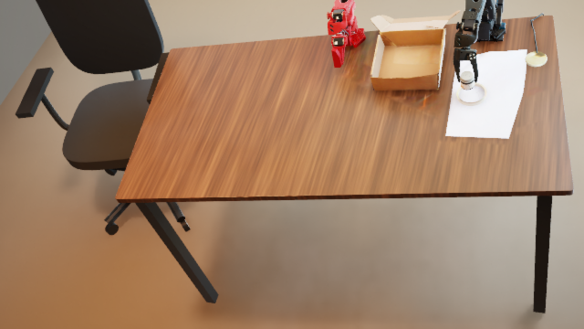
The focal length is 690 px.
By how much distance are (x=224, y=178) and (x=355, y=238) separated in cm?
83.3

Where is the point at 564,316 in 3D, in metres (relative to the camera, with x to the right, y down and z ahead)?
(0.952, 0.531, 2.404)

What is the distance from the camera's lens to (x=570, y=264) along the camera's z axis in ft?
8.261

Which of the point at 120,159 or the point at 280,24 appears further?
the point at 280,24

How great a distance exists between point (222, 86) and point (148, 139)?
0.324 meters

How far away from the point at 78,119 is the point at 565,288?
6.819 feet

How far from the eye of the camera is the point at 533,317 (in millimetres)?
2429

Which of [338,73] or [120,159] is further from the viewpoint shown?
[120,159]

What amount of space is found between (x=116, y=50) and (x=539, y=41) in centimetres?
168.8

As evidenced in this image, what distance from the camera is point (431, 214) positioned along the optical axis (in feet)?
9.196

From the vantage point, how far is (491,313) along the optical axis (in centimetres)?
247.6

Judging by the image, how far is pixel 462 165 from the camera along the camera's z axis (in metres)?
1.987

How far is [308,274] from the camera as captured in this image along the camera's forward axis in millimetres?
2769

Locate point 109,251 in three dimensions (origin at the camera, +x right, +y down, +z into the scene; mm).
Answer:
(-822, 393, 3104)

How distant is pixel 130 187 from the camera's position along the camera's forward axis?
2.266 m

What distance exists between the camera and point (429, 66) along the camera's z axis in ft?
7.442

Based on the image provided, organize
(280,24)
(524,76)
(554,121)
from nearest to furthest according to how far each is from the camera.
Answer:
(554,121), (524,76), (280,24)
